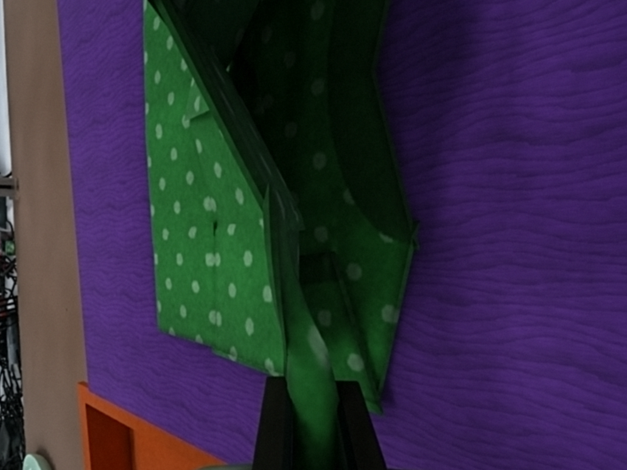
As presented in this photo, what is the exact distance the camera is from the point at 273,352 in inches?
7.13

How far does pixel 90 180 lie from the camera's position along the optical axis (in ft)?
1.184

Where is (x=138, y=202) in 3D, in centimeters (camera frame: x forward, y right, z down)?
(30.7, -14.5, -2.7)

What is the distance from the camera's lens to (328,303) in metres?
0.183

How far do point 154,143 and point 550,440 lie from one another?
27.8 cm

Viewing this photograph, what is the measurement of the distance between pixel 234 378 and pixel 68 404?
626 mm

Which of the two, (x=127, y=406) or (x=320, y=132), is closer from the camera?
(x=320, y=132)

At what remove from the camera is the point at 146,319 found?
0.309 m

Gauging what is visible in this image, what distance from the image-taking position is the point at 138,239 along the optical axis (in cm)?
31.0

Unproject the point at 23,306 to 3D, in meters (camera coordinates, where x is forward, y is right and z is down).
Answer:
(0.813, -0.650, 0.159)

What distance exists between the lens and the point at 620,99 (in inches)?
4.87

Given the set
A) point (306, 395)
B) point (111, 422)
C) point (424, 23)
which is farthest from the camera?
point (111, 422)

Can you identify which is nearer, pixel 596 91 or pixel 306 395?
pixel 306 395

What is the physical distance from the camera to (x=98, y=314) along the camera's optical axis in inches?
14.41

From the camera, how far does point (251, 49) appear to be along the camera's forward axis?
8.41 inches

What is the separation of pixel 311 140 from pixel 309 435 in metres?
0.144

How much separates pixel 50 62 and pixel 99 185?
1.502 ft

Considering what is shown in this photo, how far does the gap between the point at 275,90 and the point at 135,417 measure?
0.372m

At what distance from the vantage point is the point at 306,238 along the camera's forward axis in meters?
0.195

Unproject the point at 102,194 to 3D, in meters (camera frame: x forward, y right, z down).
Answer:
(0.348, -0.199, -0.038)

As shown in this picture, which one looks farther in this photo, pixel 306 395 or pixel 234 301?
pixel 234 301

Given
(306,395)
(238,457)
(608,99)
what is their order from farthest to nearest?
(238,457) → (608,99) → (306,395)

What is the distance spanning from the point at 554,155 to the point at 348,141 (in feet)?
0.265
